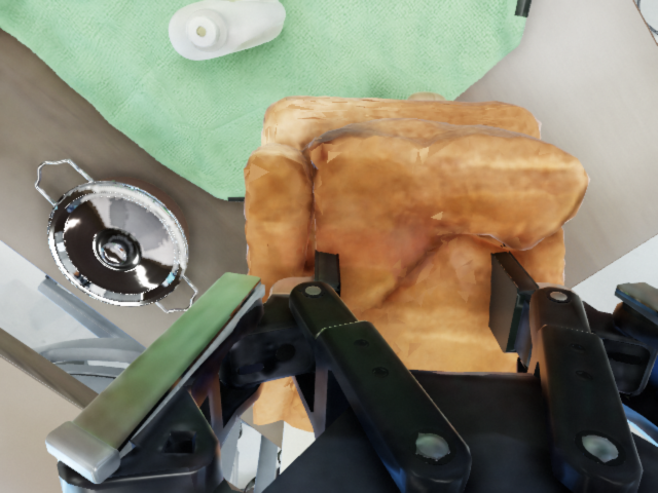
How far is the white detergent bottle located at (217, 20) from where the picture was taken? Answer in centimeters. 22.8
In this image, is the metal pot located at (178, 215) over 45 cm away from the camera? no
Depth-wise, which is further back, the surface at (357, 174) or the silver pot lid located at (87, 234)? silver pot lid located at (87, 234)
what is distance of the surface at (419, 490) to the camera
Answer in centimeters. 6.9
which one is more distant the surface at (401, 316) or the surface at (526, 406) surface at (401, 316)
